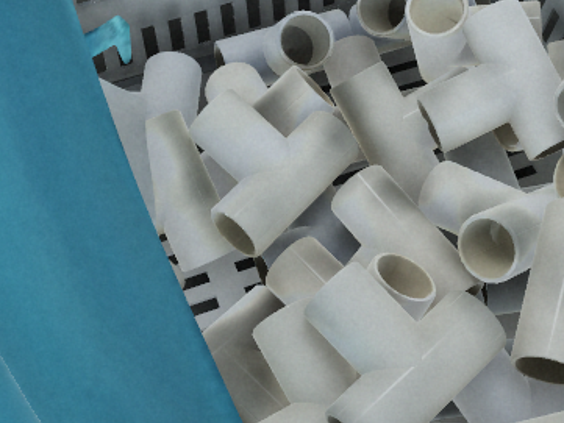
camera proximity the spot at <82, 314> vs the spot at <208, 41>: spot at <82, 314>
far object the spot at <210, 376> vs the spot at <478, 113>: spot at <478, 113>
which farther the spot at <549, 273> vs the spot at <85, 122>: spot at <549, 273>
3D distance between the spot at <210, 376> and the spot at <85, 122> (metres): 0.044
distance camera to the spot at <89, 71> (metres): 0.180
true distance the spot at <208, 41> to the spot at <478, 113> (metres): 0.105
